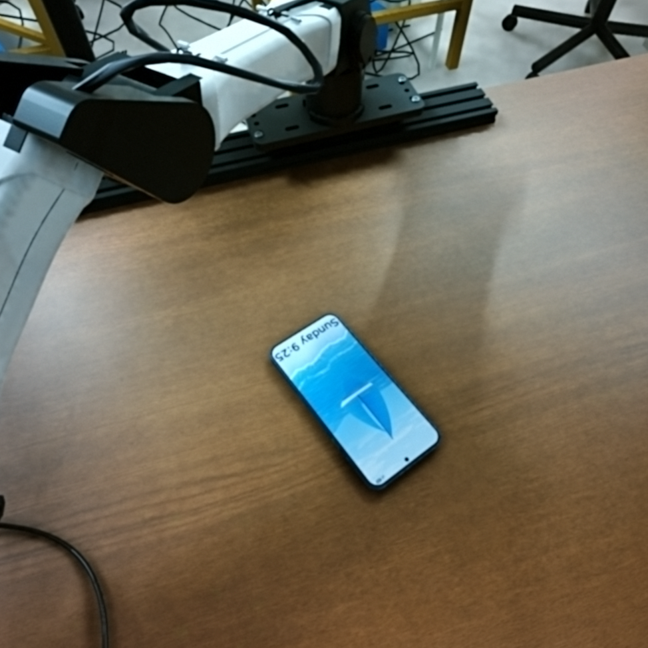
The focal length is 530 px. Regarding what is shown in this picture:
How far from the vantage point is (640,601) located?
38.6 centimetres

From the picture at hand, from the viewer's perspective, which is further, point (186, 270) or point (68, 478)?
point (186, 270)

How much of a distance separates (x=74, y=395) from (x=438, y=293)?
0.35m

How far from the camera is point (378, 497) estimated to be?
42.6 cm

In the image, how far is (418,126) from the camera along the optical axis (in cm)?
63.4

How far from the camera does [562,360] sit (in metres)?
0.49

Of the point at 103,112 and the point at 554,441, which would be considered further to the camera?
the point at 554,441

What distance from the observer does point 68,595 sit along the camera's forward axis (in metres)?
0.39

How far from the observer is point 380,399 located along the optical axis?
459mm

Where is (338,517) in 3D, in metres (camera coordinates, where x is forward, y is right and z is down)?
(0.418, 0.012, 0.153)

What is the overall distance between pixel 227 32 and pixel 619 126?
1.676 feet

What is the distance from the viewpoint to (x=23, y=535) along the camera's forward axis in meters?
0.41

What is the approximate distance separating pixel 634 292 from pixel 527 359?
0.469ft

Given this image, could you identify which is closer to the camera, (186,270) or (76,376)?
(76,376)

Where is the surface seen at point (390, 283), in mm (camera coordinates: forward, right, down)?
(537, 67, -41)

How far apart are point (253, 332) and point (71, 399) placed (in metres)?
0.17

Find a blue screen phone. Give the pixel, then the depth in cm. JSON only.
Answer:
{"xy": [320, 368], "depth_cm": 47.5}

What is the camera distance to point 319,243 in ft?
1.85

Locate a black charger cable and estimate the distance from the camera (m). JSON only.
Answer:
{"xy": [90, 569], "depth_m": 0.391}
